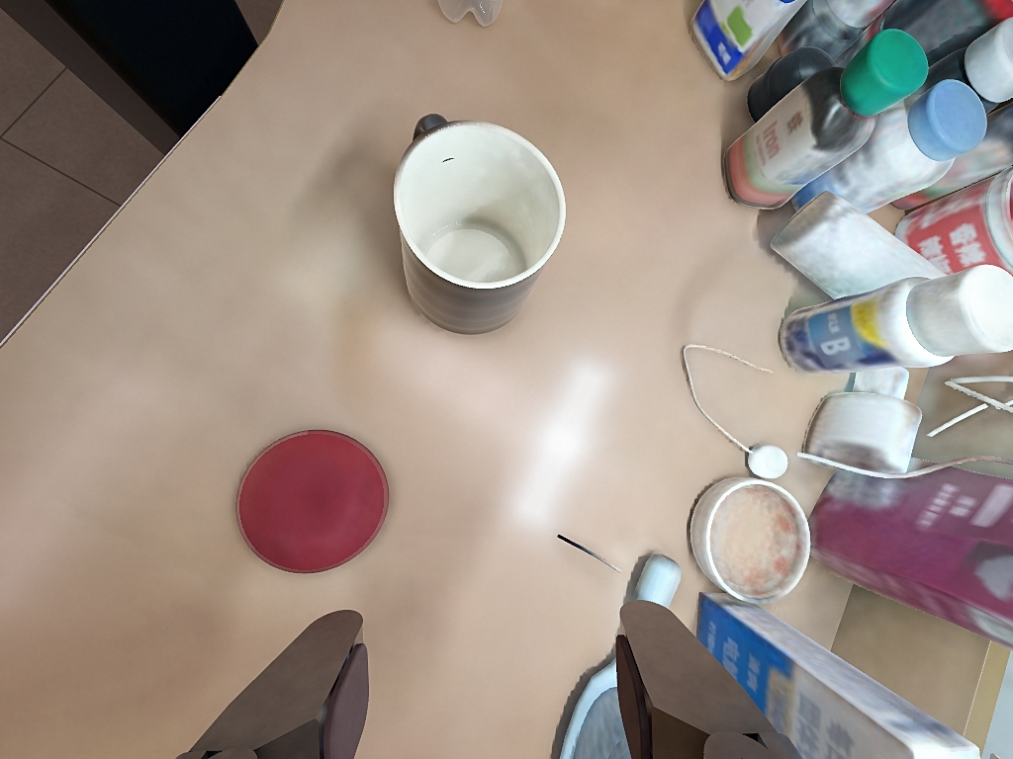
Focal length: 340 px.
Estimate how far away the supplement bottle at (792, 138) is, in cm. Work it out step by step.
True span ≈ 6.5 cm
Edge pixels: (770, 109), (820, 175)
Span in pixels = √((820 − 770)² + (175 − 109)²) = 83 px
Depth = focal length × true span ÷ span in pixels = 340 × 6.5 ÷ 83 = 26.6 cm
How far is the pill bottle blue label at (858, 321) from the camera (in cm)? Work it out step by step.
True span ≈ 5.9 cm
Edge pixels: (851, 295), (873, 370)
Span in pixels = √((873 − 851)² + (370 − 295)²) = 78 px
Depth = focal length × true span ÷ span in pixels = 340 × 5.9 ÷ 78 = 25.7 cm
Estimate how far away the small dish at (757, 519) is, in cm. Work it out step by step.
True span ≈ 9.5 cm
Edge pixels: (750, 477), (750, 602)
Span in pixels = 602 − 477 = 125 px
Depth = focal length × true span ÷ span in pixels = 340 × 9.5 ÷ 125 = 25.8 cm
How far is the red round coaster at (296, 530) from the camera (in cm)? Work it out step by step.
True span ≈ 9.5 cm
Edge pixels: (261, 451), (361, 551)
Span in pixels = √((361 − 261)² + (551 − 451)²) = 141 px
Depth = focal length × true span ÷ span in pixels = 340 × 9.5 ÷ 141 = 22.9 cm
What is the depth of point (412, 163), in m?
0.174
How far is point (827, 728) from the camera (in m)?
0.179
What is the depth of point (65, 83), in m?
0.918
